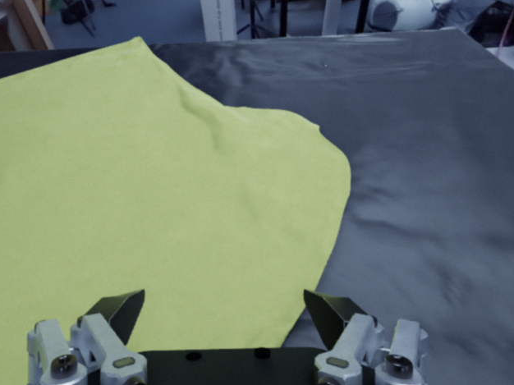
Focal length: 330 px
Prompt: Given the gripper's current pointing direction, how far ahead of the fingertips is the spot at 127,231?
Response: approx. 93 millimeters

Prompt: The spot at 127,231: lateral and vertical shift needed to align the TCP?
Response: 82 millimeters left / 20 millimeters up

Prompt: Work out how much the end effector should move sideways and vertically to point at the spot at 336,232.
Response: 91 millimeters right / 23 millimeters up

Prompt: How much higher or lower than the tool line is the spot at 455,295, as seen by the wrist camera?
Response: 14 millimeters down

Prompt: what is distance of the spot at 336,232 to the camera
Response: approx. 264 millimeters

